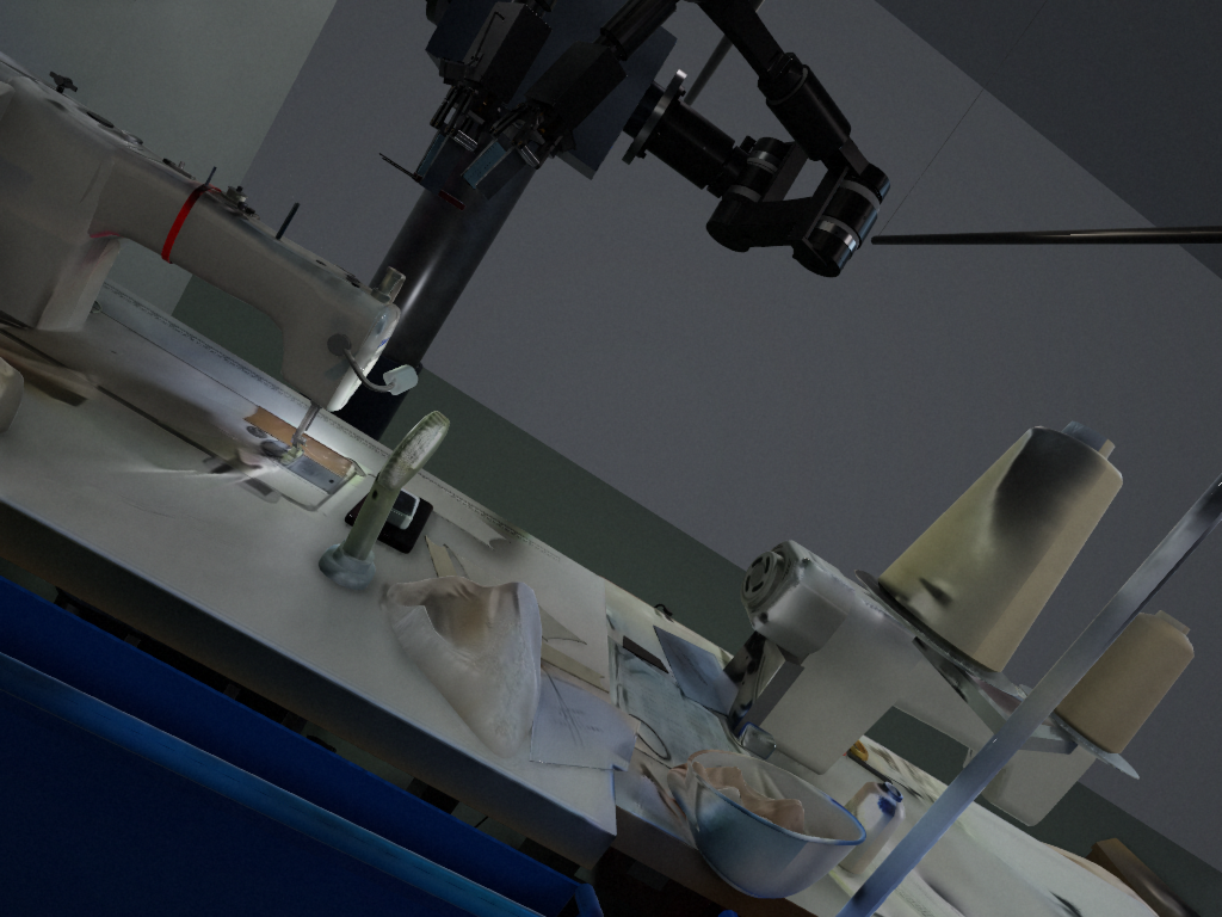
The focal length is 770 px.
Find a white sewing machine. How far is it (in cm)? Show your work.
Pixel: (81, 194)
Endpoints: (106, 392), (224, 191)
Span in the image = √((224 - 106)² + (392 - 191)²) = 233 px
Actual span ≈ 24.1 cm
Distance from the camera = focal length × actual span / span in the image = 770 × 24.1 / 233 = 79.6 cm
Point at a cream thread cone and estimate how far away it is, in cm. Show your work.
Pixel: (957, 571)
Endpoints: (932, 636), (1075, 421)
Span in the image = √((1075 - 932)² + (636 - 421)²) = 258 px
Actual span ≈ 23.4 cm
Distance from the camera = focal length × actual span / span in the image = 770 × 23.4 / 258 = 69.8 cm
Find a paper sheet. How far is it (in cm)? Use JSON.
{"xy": [563, 703], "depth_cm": 77.2}
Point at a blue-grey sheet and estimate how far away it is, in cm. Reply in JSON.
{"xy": [695, 668], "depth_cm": 111.6}
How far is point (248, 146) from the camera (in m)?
2.29
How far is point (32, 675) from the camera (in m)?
0.45
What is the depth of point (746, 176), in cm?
126.5
